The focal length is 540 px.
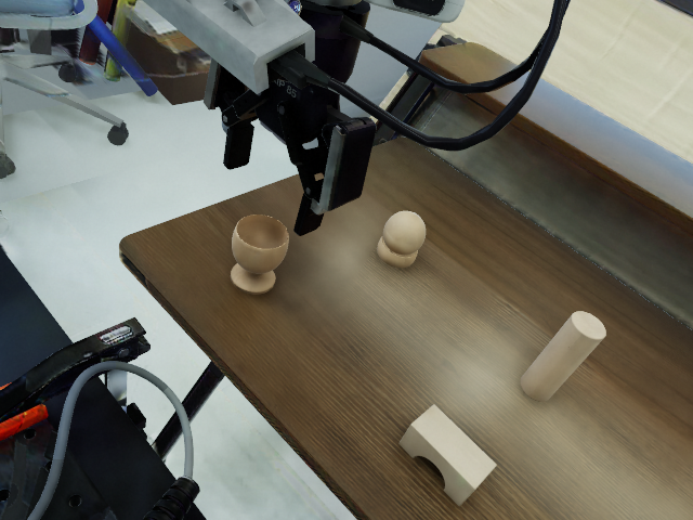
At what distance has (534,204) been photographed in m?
0.709

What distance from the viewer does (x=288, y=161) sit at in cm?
193.6

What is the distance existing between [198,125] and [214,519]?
138.5 cm

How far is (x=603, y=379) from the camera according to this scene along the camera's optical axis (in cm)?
52.4

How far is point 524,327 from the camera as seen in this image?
549mm

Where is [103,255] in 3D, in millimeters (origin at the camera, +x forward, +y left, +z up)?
(1402, 626, 13)

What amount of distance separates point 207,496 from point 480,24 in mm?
944

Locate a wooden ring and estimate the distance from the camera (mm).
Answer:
(403, 262), 559 mm

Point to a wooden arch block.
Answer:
(425, 440)

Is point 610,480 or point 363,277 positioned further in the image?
point 363,277

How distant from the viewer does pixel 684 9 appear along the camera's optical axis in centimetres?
67.8

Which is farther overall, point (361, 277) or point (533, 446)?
point (361, 277)

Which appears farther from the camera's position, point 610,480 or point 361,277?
point 361,277

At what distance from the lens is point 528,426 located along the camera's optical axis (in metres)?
0.460

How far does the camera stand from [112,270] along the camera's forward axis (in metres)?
1.373

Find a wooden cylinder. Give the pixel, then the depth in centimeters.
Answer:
[563, 361], 44.6 centimeters

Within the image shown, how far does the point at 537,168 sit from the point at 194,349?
88.2cm

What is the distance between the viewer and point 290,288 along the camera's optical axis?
0.505 m

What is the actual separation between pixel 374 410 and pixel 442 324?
12.8 cm

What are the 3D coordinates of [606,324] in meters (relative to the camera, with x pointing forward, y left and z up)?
(0.588, -0.281, -0.070)

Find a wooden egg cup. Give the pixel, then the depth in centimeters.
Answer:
(258, 241), 48.7 centimeters
